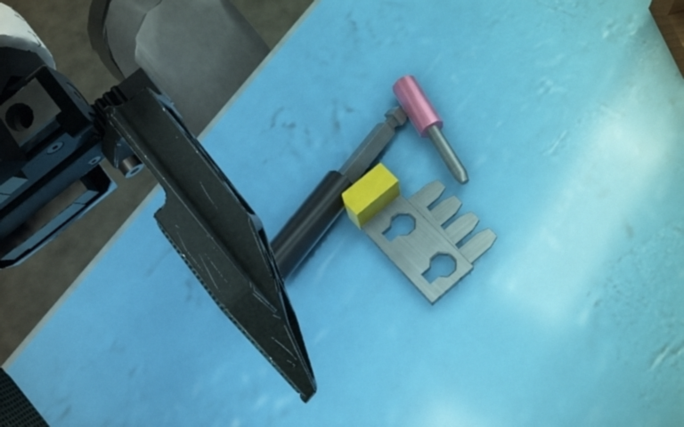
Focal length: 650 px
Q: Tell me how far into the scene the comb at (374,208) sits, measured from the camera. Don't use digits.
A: ten inches
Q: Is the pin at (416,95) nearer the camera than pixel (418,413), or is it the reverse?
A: pixel (418,413)
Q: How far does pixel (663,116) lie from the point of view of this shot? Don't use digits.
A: eleven inches
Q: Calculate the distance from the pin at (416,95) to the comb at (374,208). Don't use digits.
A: two inches
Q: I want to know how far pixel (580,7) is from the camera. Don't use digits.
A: twelve inches
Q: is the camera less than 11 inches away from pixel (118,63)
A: no
